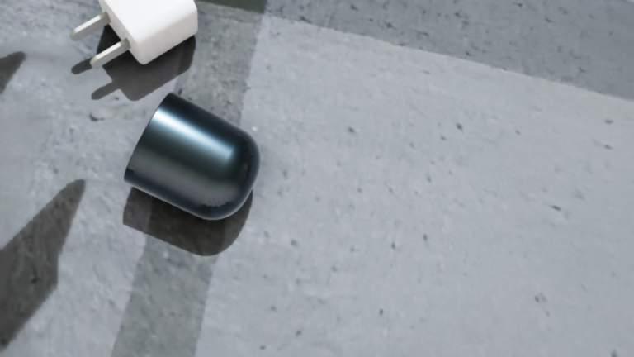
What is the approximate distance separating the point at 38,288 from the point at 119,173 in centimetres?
5.0

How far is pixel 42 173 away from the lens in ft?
0.648

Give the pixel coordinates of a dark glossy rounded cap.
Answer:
[182, 171]

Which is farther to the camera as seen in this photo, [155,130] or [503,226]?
[503,226]

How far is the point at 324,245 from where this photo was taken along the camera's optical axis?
217mm

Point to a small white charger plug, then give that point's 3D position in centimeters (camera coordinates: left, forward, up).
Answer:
[138, 31], at (6.4, 19.1, 5.3)

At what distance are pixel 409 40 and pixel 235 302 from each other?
0.139 m

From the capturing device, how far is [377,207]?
0.739 feet

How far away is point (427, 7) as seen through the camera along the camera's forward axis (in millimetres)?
250

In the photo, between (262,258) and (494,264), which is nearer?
(262,258)

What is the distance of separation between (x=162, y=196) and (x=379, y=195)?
0.090m

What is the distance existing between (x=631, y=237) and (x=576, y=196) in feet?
0.110

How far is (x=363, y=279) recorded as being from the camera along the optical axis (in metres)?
0.218

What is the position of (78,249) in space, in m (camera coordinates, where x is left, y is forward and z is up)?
(0.087, 0.195, -0.026)

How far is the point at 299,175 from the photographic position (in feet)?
0.722

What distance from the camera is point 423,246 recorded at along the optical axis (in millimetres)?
227

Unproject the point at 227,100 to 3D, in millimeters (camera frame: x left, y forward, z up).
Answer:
(37, 219, 32)

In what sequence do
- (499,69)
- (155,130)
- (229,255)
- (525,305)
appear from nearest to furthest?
(155,130), (229,255), (525,305), (499,69)

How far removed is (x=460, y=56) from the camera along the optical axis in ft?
0.817
